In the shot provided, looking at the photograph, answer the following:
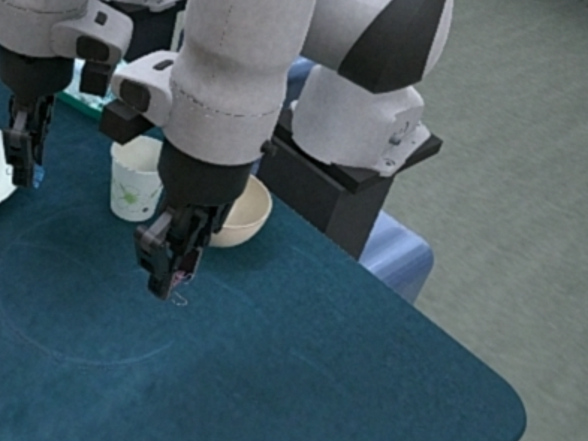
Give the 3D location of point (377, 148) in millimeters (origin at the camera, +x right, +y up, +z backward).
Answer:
(111, 97, -1110)

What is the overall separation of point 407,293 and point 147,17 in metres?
0.74

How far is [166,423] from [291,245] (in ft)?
1.01

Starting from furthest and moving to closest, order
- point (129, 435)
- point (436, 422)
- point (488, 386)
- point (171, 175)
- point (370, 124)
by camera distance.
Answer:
1. point (370, 124)
2. point (488, 386)
3. point (436, 422)
4. point (129, 435)
5. point (171, 175)

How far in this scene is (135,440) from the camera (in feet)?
2.40

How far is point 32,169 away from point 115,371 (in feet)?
0.74

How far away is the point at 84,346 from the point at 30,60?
0.930ft

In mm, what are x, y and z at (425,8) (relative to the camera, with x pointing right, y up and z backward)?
(93, 151, -588)

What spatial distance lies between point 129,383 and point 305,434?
0.17 m

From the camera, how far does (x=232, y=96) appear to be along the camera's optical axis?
56.8cm

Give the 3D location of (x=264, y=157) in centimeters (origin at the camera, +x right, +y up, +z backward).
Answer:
(-4.4, 9.1, -118.5)

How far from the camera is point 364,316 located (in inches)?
36.80

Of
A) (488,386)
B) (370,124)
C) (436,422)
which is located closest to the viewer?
(436,422)

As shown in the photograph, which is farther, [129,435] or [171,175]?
[129,435]

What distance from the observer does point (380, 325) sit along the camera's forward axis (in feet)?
3.06

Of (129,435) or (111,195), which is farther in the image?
(111,195)

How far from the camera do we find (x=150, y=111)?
0.61 metres

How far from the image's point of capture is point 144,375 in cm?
78.6

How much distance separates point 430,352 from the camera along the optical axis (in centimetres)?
92.1

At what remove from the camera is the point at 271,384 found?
0.82m

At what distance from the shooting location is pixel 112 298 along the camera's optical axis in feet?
2.79

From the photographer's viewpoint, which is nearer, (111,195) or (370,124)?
(111,195)
